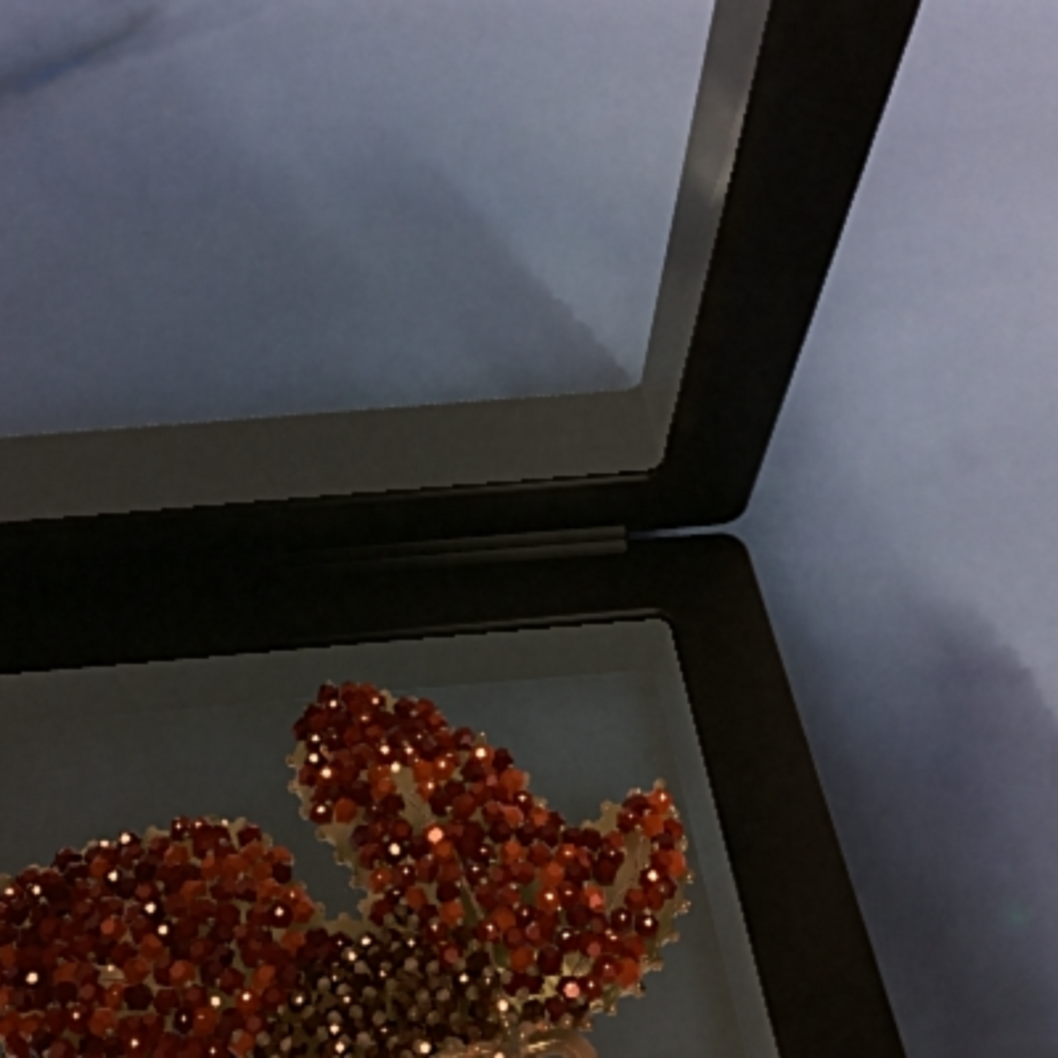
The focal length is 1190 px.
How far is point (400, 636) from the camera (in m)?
0.090
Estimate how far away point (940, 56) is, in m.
0.143
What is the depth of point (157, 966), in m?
0.070
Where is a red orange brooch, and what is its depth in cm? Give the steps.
Position in the image: (443, 855)
Opposite edges: (21, 868), (690, 868)
Span in pixels = 690 - 21 = 669 px
Real span: about 4.3 cm
Distance from the camera = focal length * real span / span in pixels = 1190 * 4.3 / 669 = 7.6 cm
